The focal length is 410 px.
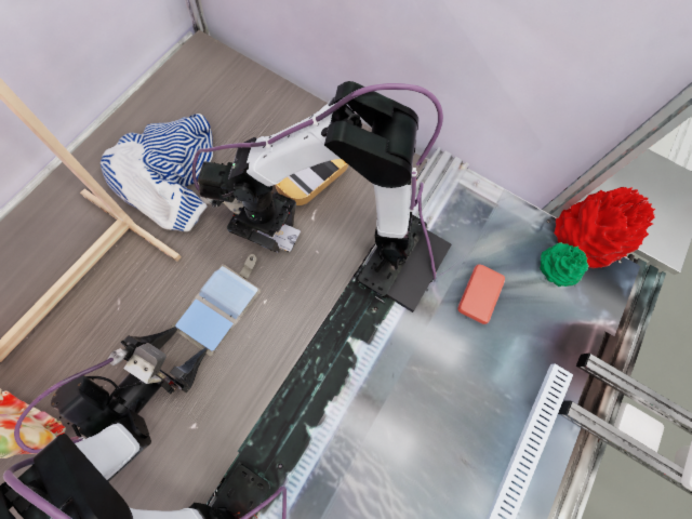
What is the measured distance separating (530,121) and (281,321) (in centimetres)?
64.8

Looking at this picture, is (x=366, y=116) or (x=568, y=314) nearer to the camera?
(x=366, y=116)

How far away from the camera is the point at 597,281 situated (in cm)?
94.0

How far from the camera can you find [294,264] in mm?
900

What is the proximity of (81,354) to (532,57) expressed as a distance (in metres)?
1.001

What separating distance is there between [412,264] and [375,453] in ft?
1.271

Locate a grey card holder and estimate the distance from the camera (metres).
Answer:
(222, 310), 0.853 metres

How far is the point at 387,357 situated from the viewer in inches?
33.31

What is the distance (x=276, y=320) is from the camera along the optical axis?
2.811ft

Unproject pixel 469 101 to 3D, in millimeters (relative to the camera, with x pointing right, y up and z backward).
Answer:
(260, 332, -864)

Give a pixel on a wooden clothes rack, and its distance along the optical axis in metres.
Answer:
[9,95], 0.520 metres

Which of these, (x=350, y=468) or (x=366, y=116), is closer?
(x=366, y=116)

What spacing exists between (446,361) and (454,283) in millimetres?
171

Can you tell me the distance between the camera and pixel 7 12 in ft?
2.375

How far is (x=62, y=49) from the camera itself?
0.845 metres

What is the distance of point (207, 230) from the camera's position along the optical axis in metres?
0.909

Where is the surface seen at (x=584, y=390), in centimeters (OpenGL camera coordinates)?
(50.3, -27.7, -86.8)

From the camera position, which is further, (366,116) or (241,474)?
(241,474)

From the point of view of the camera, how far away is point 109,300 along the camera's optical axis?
843 millimetres
